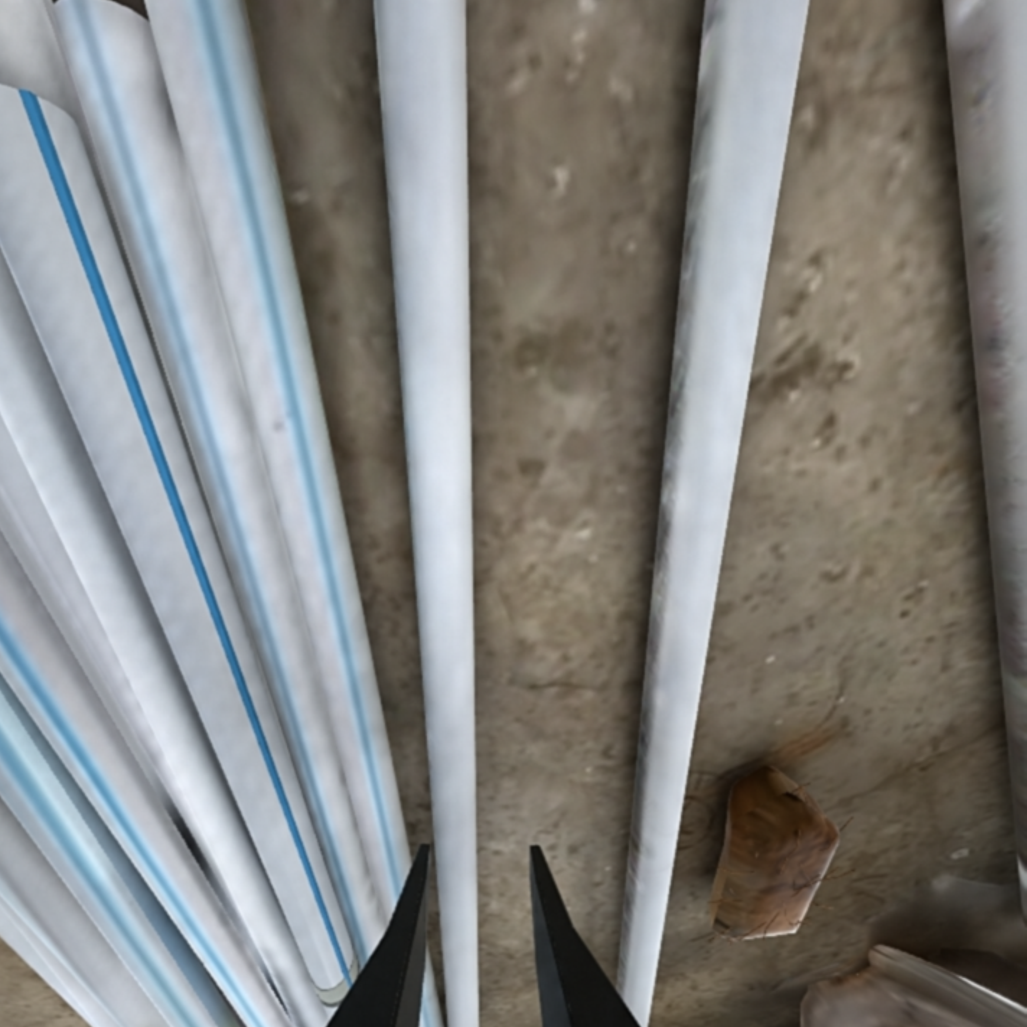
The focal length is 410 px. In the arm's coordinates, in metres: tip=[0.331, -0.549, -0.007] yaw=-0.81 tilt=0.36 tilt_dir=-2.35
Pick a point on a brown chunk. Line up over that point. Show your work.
Brown chunk: pixel (762, 822)
Where the gripper would land: (478, 774)
Offset right in the picture ≈ 0.099 m
Offset up in the picture ≈ 0.000 m
Picture right, in the arm's axes = (cos(yaw), sin(yaw)) = (cos(-0.81), sin(-0.81)) = (0.689, -0.724)
Picture up, in the arm's axes = (-sin(yaw), cos(yaw)) = (0.724, 0.689)
Move = offset right × picture right + offset up × picture up = 0.099 × (0.689, -0.724) + 0.000 × (0.724, 0.689) = (0.068, -0.072) m
New position = tip + move = (0.331, -0.549) + (0.068, -0.072) = (0.399, -0.621) m
Distance to move = √(0.068² + (-0.072)²) = 0.099 m
Lined up already (within 0.02 m)? 0.099 ≥ 0.02, so no
